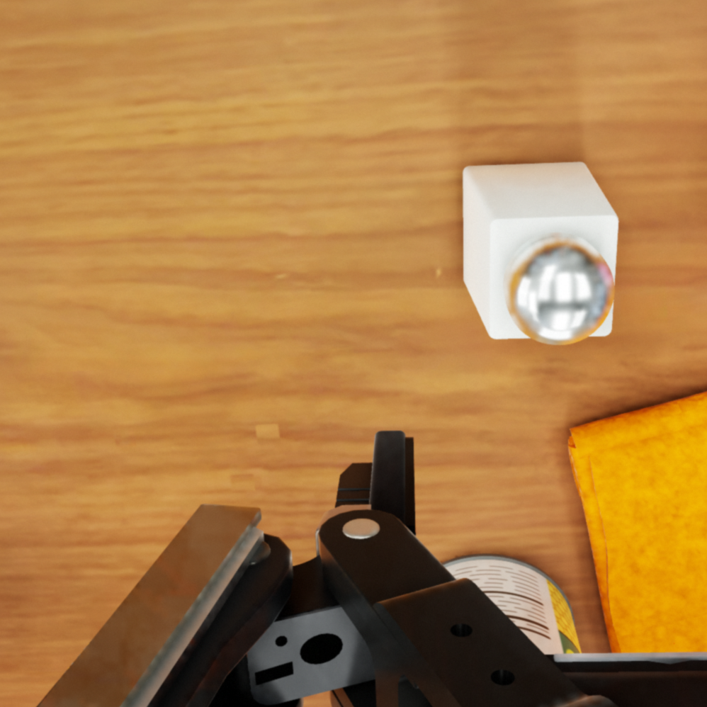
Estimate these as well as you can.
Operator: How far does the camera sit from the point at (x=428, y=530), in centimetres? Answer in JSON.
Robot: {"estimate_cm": 29.7}
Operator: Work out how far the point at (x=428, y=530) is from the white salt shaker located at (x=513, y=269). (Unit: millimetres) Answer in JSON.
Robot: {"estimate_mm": 134}
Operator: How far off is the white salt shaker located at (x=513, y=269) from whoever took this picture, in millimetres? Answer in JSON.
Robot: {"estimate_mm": 188}
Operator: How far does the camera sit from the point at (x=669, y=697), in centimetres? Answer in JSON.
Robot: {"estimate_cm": 9.3}
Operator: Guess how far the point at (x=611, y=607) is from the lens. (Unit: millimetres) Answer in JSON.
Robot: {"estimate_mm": 289}
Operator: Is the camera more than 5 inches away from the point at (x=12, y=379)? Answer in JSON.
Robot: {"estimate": true}
